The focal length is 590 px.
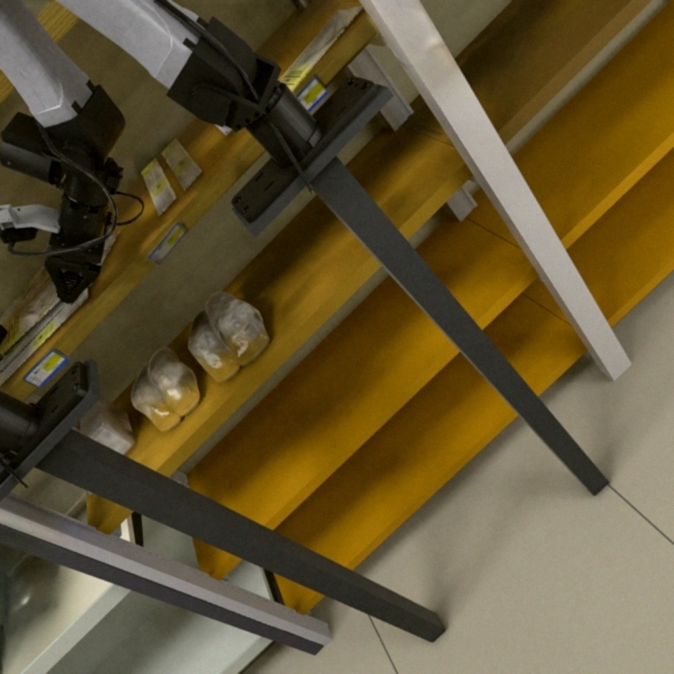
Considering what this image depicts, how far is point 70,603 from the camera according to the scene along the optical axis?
45.24 inches

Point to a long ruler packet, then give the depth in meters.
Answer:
[35,346], 0.873 meters

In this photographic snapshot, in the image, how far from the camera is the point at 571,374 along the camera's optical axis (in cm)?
139.9

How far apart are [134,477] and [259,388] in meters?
0.670

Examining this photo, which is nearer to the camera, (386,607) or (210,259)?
(386,607)

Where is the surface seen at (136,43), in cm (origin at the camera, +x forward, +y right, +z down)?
(55.4, -19.0, -27.7)

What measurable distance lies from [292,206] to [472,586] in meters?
0.898

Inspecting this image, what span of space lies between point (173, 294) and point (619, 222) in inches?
41.39

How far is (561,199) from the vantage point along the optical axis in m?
1.172

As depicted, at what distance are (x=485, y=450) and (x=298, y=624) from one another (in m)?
0.592

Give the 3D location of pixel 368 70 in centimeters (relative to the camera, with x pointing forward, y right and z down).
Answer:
(109.0, 5.8, -49.5)

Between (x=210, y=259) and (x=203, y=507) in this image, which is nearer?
(x=203, y=507)

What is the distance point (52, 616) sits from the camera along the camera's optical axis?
1.162 m

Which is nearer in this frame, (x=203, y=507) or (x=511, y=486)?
(x=203, y=507)

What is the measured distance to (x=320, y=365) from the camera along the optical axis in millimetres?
1349

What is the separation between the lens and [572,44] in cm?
95.9

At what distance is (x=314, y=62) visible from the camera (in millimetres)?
802

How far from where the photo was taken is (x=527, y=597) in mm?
1180
